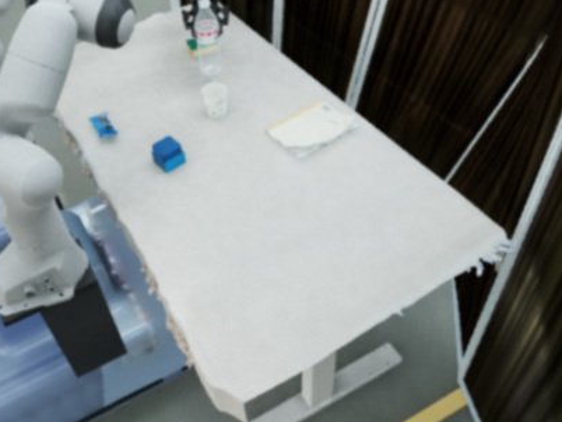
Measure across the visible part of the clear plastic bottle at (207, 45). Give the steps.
Actual size ≈ 19.6 cm
Edges: (204, 8), (211, 75)
Size in pixels = √((211 - 204)² + (75 - 8)²) = 67 px
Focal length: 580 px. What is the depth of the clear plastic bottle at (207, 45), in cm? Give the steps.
Distance = focal length × actual size / size in pixels = 580 × 19.6 / 67 = 169.7 cm
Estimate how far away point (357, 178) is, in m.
1.425
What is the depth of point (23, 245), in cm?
117.3
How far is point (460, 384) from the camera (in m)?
1.757
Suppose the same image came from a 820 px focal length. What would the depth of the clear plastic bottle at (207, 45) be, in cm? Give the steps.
Distance = focal length × actual size / size in pixels = 820 × 19.6 / 67 = 239.9 cm
